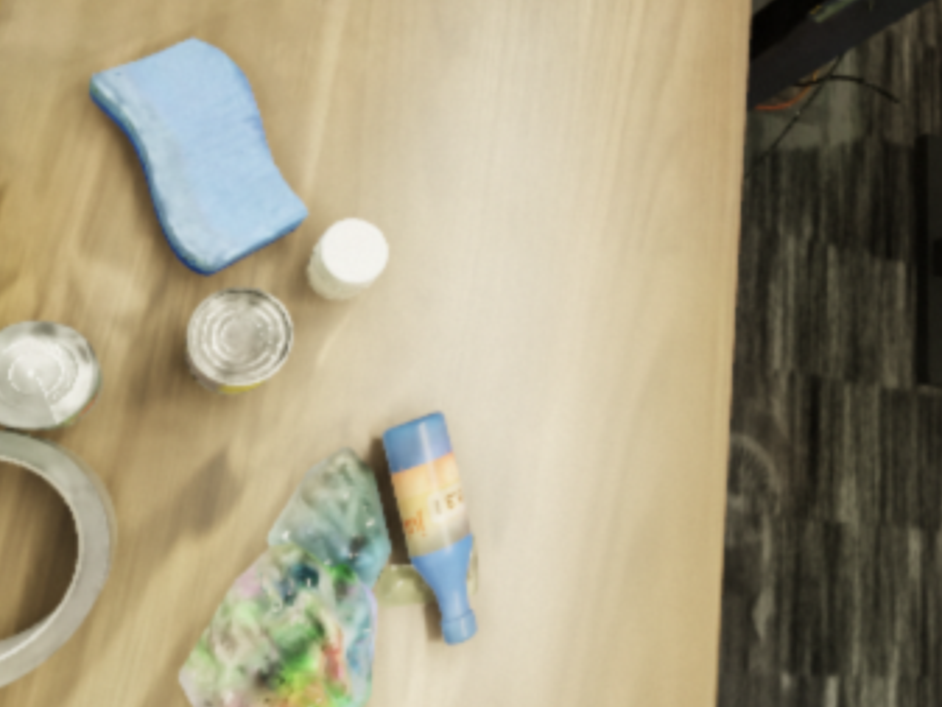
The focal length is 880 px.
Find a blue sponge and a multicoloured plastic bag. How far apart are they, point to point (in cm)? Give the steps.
Blue sponge: pixel (155, 104), depth: about 44.2 cm
Multicoloured plastic bag: pixel (278, 618), depth: about 41.9 cm
Difference across the image: about 26.0 cm
Depth difference = 44.2 - 41.9 = 2.3 cm
Total distance = sqrt(difference across the image^2 + depth difference^2) = sqrt(26.0^2 + 2.3^2) = 26.1 cm
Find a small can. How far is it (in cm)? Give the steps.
Location: (247, 336)
Edge pixels: (238, 288), (238, 394)
Size in the image = 394 - 288 = 106 px
Actual size: about 5.2 cm
Distance = focal length * actual size / size in the image = 880 * 5.2 / 106 = 43.2 cm
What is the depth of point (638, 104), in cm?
59.4
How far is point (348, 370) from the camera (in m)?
0.481
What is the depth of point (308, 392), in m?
0.470
